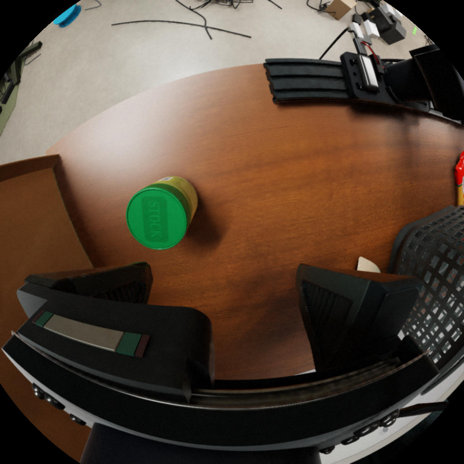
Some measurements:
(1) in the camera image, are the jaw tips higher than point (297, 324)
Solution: Yes.
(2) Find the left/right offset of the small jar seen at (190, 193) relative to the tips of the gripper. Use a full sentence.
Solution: The sideways correction needed to align the end effector with the small jar seen at (190, 193) is 1.6 inches to the left.
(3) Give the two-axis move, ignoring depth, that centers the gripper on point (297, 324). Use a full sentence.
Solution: The alignment correction needed for point (297, 324) in the gripper's own frame is 6.0 inches to the right and 9.9 inches down.
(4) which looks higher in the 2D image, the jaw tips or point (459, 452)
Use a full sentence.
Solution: The jaw tips are higher in the 2D image.
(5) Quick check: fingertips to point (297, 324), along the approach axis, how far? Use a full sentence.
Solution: Projected onto the approach axis, the distance from the fingertips to point (297, 324) comes to 7.3 inches.
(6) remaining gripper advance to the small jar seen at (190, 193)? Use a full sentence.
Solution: For the fingertips to be even with the small jar seen at (190, 193), the arm must advance 4.4 inches.
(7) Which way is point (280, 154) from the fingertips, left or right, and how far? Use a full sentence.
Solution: The TCP must translate sideways to align with point (280, 154), by 2.8 inches to the right.
